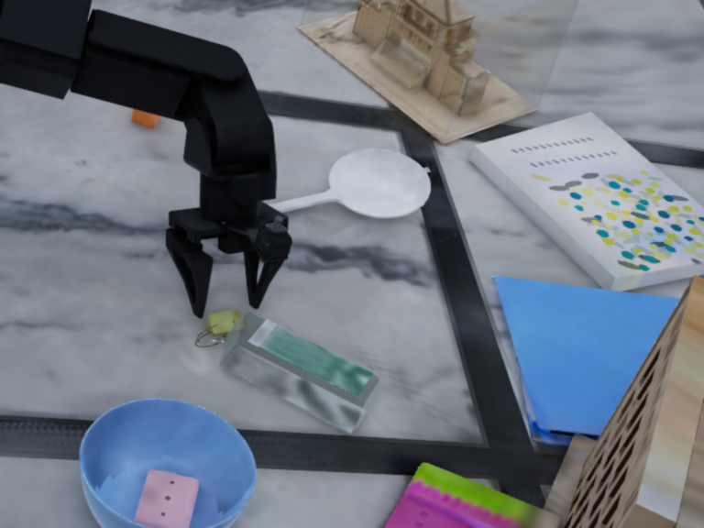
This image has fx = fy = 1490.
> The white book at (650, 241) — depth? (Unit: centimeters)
176
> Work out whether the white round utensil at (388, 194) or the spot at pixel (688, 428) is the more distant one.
white round utensil at (388, 194)
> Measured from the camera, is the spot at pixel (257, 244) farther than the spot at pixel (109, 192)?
no
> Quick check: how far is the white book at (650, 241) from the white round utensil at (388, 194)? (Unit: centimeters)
32
